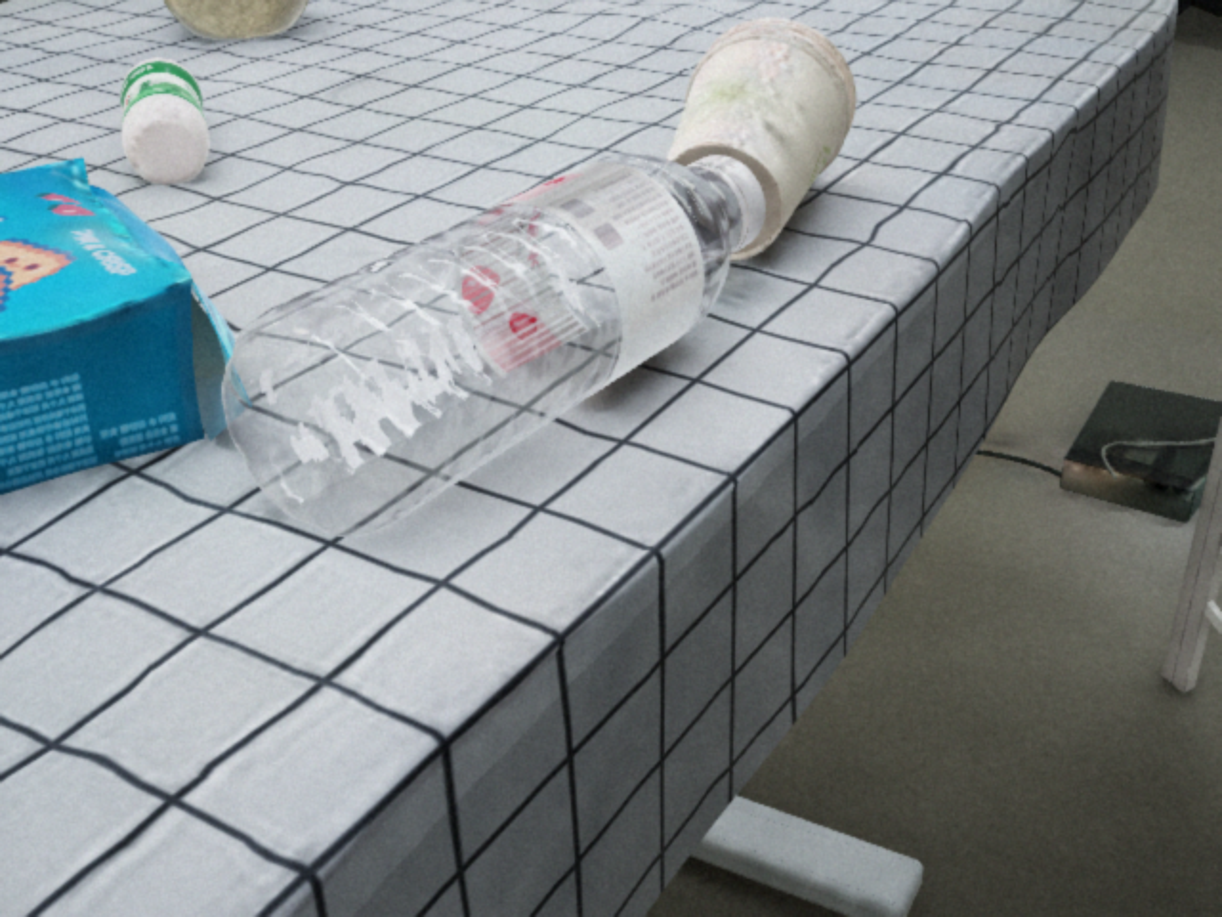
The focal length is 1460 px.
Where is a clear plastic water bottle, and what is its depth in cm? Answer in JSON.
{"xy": [352, 426], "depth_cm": 37.1}
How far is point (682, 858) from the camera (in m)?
0.471
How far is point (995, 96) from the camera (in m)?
0.775
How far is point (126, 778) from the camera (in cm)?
31.7
